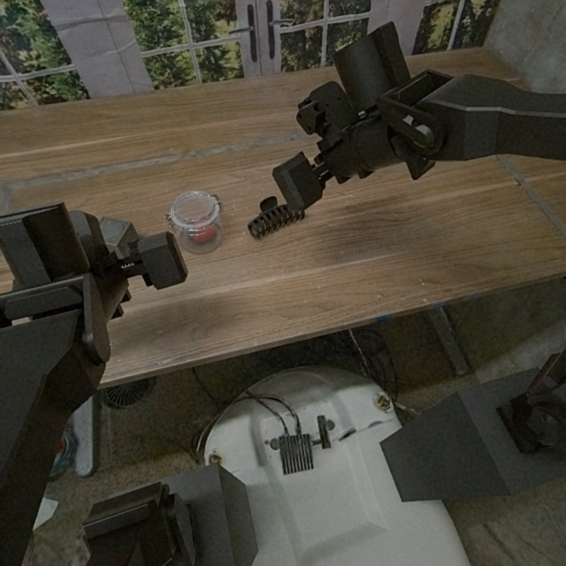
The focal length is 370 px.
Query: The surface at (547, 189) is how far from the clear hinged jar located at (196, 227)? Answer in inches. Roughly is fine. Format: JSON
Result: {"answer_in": 28}
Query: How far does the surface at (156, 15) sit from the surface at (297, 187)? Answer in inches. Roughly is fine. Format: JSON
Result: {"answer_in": 26}
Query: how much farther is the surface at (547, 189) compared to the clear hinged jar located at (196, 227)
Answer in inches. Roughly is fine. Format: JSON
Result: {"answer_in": 6}
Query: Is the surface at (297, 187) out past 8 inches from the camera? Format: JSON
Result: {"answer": true}
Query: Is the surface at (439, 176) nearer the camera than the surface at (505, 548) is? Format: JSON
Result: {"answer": true}
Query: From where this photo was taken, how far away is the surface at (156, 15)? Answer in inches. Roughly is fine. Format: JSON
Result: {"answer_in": 32}
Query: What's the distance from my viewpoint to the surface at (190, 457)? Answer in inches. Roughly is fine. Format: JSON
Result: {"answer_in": 50}
